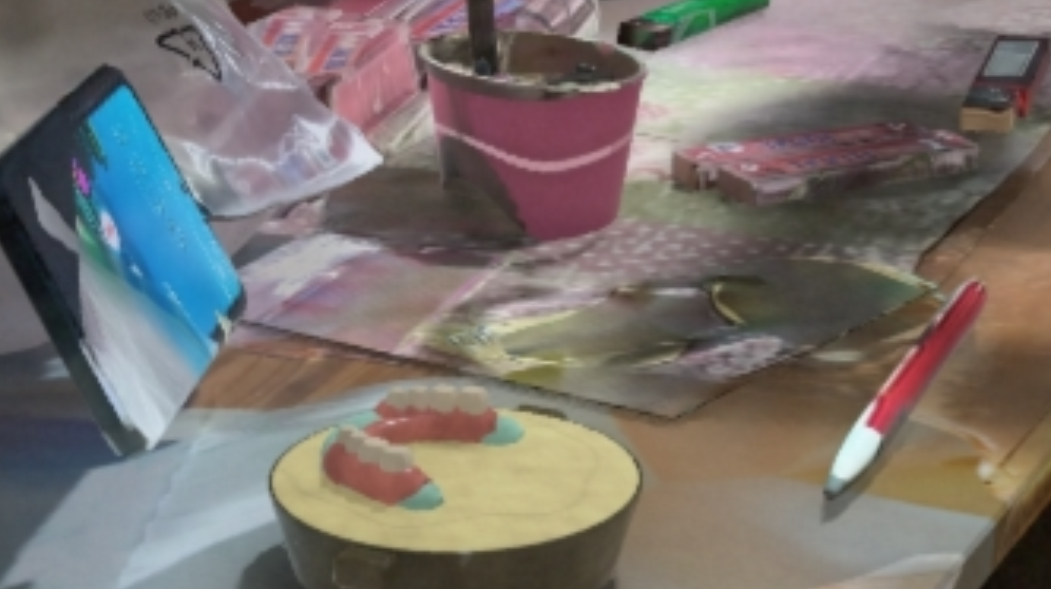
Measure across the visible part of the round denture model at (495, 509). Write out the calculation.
True span ≈ 8.6 cm
Opposite edges: (269, 494), (632, 519)
Span in the image = sqrt((632 - 269)^2 + (519 - 494)^2) = 364 px
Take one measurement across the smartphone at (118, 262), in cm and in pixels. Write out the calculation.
True span ≈ 7.8 cm
Opposite edges: (38, 117), (191, 392)
Span in the image = sqrt((191 - 38)^2 + (392 - 117)^2) = 315 px
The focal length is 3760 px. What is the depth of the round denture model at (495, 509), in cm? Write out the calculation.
Depth = focal length * true span / span in the image = 3760 * 8.6 / 364 = 88.8 cm
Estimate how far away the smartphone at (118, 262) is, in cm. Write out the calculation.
Depth = focal length * true span / span in the image = 3760 * 7.8 / 315 = 93.1 cm
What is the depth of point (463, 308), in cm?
107.9
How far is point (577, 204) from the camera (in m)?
1.132
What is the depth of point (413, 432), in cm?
91.9
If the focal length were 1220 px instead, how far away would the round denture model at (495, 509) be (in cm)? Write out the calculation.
Depth = focal length * true span / span in the image = 1220 * 8.6 / 364 = 28.8 cm
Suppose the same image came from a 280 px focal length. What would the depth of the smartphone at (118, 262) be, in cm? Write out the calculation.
Depth = focal length * true span / span in the image = 280 * 7.8 / 315 = 6.9 cm
